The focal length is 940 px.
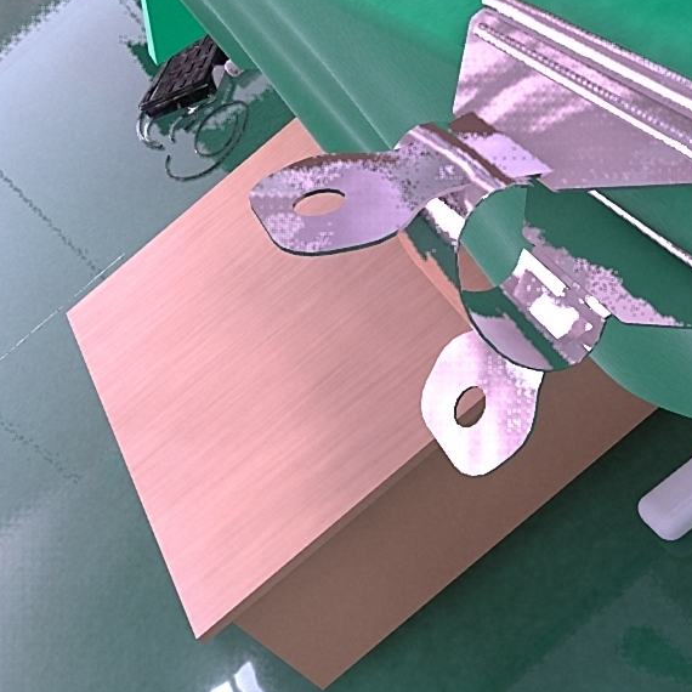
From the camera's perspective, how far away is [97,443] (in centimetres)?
148.0

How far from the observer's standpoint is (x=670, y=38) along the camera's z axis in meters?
0.14

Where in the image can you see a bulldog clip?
(571, 129)

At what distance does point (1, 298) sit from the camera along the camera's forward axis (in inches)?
79.05

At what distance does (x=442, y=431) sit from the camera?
0.17 m

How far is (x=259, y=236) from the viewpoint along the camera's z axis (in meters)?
1.23

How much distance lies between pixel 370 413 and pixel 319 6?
699 mm

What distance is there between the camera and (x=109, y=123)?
231.8 cm

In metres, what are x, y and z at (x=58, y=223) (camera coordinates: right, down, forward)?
(-0.647, -0.275, 2.095)

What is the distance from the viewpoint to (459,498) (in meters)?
0.94

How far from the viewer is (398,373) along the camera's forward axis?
93.5 centimetres

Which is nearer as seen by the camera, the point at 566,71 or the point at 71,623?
the point at 566,71

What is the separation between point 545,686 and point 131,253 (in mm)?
1227

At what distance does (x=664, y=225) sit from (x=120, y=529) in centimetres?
125.8

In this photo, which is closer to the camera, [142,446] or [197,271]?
[142,446]

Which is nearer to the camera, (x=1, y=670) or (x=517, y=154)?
(x=517, y=154)

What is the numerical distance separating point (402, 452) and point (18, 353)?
116.7 cm

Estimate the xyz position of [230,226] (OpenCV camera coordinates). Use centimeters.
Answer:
(-15.9, -16.4, 128.6)
